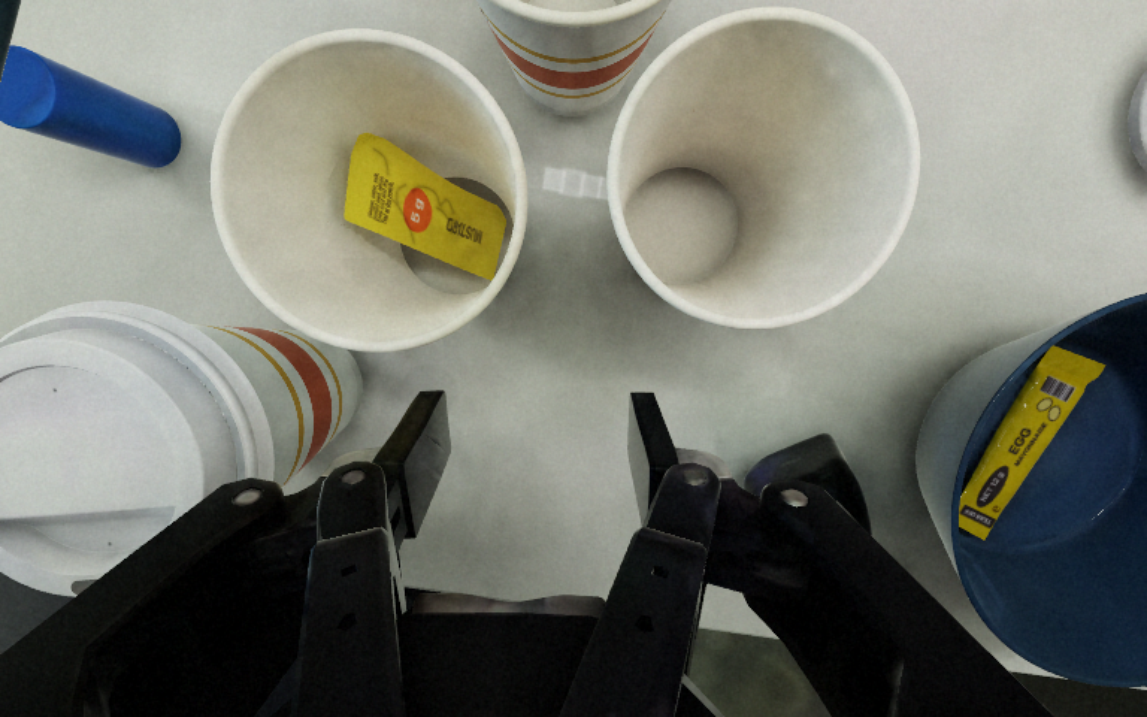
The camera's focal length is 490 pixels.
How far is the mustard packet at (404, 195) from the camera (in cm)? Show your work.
Real span ~ 7.4 cm
Edges: (349, 172), (503, 237)
Span in pixels = sqrt((503 - 349)**2 + (237 - 172)**2) = 167 px
Distance from the camera = focal length * real span / span in pixels = 490 * 7.4 / 167 = 21.7 cm
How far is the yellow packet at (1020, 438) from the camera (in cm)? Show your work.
Real span ~ 2.6 cm
Edges: (1000, 424), (1042, 453)
Span in pixels = sqrt((1042 - 1000)**2 + (453 - 424)**2) = 51 px
Distance from the camera = focal length * real span / span in pixels = 490 * 2.6 / 51 = 25.0 cm
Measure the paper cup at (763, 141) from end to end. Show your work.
Real span ~ 8.8 cm
Edges: (763, 7), (763, 330)
Span in pixels = 330 - 7 = 323 px
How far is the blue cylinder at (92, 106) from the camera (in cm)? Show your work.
Real span ~ 2.8 cm
Edges: (79, 146), (100, 82)
Span in pixels = sqrt((100 - 79)**2 + (146 - 82)**2) = 67 px
Distance from the camera = focal length * real span / span in pixels = 490 * 2.8 / 67 = 20.5 cm
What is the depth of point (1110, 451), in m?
0.270
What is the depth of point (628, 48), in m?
0.172
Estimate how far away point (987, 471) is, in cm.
26.3
